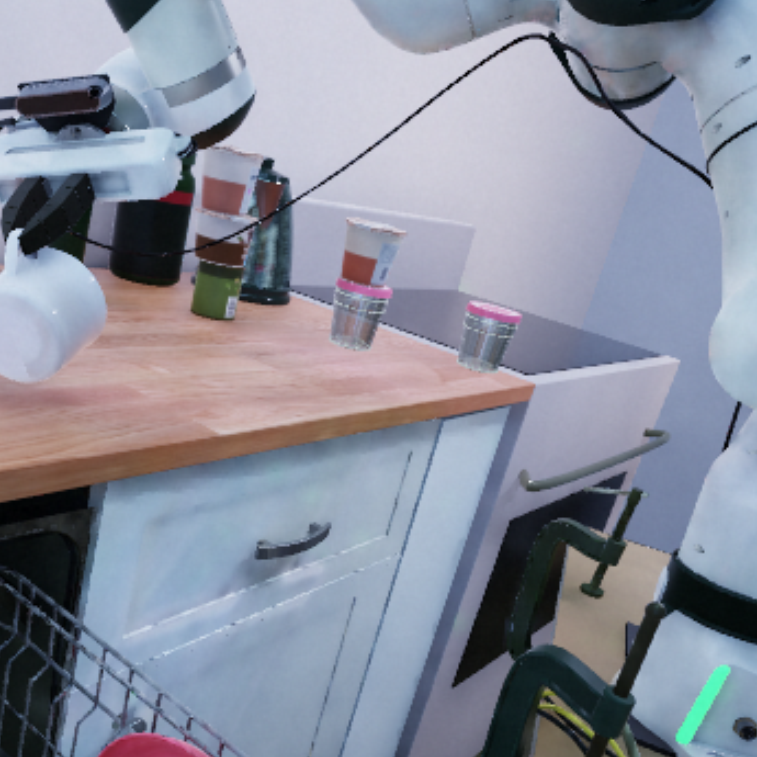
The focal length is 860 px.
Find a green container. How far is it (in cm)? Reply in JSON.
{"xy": [211, 277], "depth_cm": 121.5}
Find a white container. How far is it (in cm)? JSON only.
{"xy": [55, 299], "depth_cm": 70.2}
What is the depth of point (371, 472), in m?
1.090
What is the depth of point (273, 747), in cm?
119.6
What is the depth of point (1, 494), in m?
0.626
